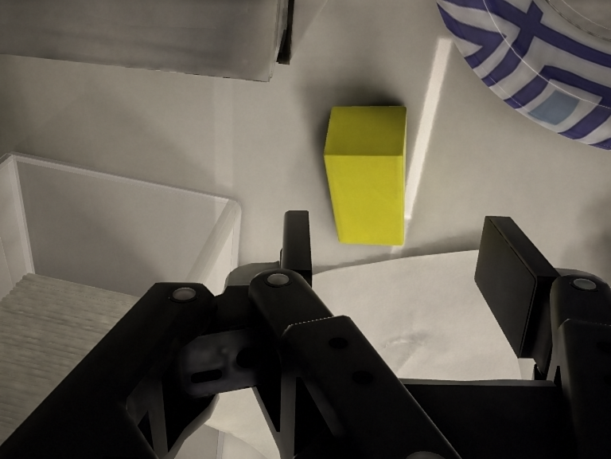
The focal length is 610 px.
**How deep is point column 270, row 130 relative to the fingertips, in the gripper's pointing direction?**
roughly 9.2 cm

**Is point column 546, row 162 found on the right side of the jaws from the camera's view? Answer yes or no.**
yes

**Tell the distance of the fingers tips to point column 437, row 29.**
roughly 9.1 cm

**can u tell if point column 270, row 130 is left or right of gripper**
left

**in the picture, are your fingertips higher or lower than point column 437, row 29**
lower

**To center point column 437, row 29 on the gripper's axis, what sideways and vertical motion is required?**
2.4 cm right, 5.0 cm up

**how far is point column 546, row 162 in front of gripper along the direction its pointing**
roughly 7.1 cm

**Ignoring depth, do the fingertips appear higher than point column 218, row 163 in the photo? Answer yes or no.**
no

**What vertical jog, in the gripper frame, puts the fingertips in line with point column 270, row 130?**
0.8 cm up

